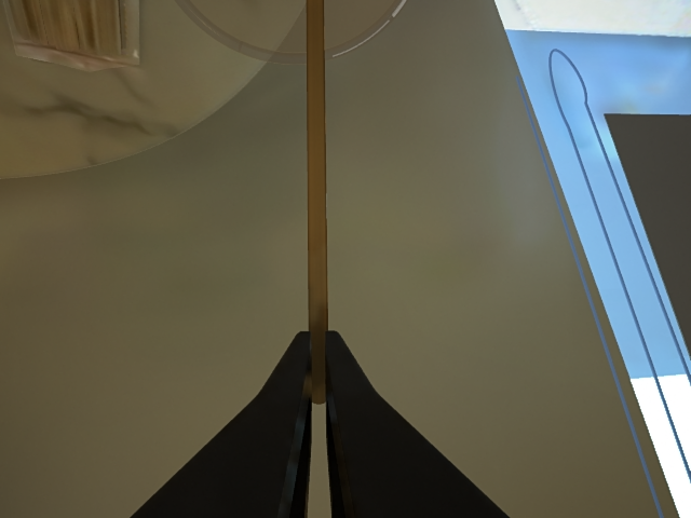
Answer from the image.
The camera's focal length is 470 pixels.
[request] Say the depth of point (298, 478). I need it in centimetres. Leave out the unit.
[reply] 9.6
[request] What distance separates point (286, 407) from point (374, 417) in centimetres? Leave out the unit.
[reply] 1.4
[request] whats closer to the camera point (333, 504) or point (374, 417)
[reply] point (374, 417)
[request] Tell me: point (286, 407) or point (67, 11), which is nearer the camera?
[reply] point (286, 407)
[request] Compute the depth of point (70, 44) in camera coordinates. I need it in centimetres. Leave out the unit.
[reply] 36.6
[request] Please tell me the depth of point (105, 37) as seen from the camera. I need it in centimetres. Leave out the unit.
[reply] 36.6
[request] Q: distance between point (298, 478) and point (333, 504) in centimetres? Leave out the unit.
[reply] 0.9
